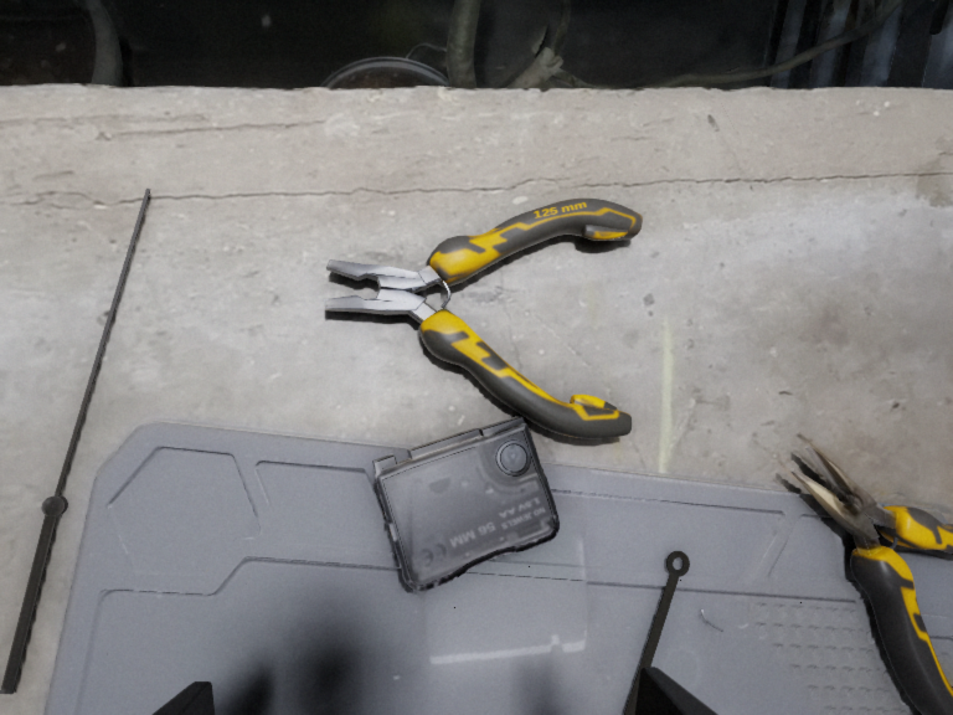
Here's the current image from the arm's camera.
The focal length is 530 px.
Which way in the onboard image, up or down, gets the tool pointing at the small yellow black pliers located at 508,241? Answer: Go up to aim at the small yellow black pliers located at 508,241.
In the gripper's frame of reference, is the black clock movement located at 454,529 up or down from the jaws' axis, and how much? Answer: The TCP, moving up or down in the gripper frame to center on the black clock movement located at 454,529, needs to go 0.6 inches down.
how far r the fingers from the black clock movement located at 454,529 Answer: Estimated at 3.3 inches.
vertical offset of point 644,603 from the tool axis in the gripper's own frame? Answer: The gripper's vertical error to point 644,603, expressed in its own frame, is 2.4 inches down.
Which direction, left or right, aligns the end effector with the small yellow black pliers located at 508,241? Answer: Right, no doubt.
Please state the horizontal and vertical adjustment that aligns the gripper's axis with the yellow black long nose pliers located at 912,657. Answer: Aligning the claw with the yellow black long nose pliers located at 912,657 in the end effector's frame takes 7.4 inches to the right and 3.1 inches down.
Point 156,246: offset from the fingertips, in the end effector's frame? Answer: The hand-frame displacement from the fingertips to point 156,246 is 4.0 inches to the left, 3.1 inches up and 5.0 inches forward.
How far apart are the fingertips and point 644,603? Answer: I estimate 5.4 inches.
